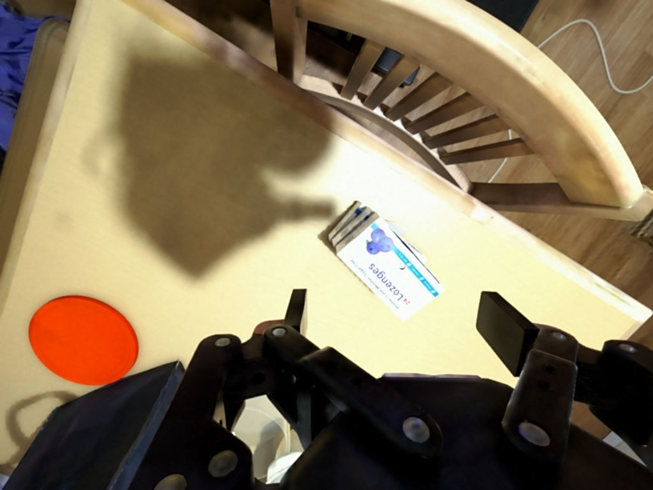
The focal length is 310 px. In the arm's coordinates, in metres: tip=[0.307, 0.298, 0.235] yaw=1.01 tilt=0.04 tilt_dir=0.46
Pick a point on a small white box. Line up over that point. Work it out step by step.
Small white box: at (375, 240)
Where the gripper would land: (347, 203)
Gap right in the picture ≈ 0.024 m
Gap up in the picture ≈ -0.025 m
Picture right, in the arm's axes = (cos(yaw), sin(yaw)) = (cos(1.01), sin(1.01)) = (0.532, 0.847)
Picture up, in the arm's axes = (-sin(yaw), cos(yaw)) = (-0.847, 0.532)
Move = gap right · picture right + gap up · picture up = 0.024 · (0.532, 0.847) + (-0.025) · (-0.847, 0.532) = (0.034, 0.007) m
Goal = tip + move = (0.307, 0.298) + (0.034, 0.007) = (0.341, 0.305) m
Distance to move = √(0.034² + 0.007²) = 0.035 m
Lined up before moving (within 0.02 m)? 0.035 ≥ 0.02, so no
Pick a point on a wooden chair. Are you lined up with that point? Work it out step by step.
Wooden chair: at (488, 46)
Where the gripper would land: (347, 203)
Gap right in the picture ≈ 0.113 m
Gap up in the picture ≈ 0.161 m
Picture right, in the arm's axes = (cos(yaw), sin(yaw)) = (cos(1.01), sin(1.01)) = (0.532, 0.847)
Picture up, in the arm's axes = (-sin(yaw), cos(yaw)) = (-0.847, 0.532)
Move = gap right · picture right + gap up · picture up = 0.113 · (0.532, 0.847) + 0.161 · (-0.847, 0.532) = (-0.076, 0.181) m
Goal = tip + move = (0.307, 0.298) + (-0.076, 0.181) = (0.231, 0.479) m
Distance to move = √((-0.076)² + 0.181²) = 0.196 m
Lined up (within 0.02 m)? 0.196 ≥ 0.02, so no
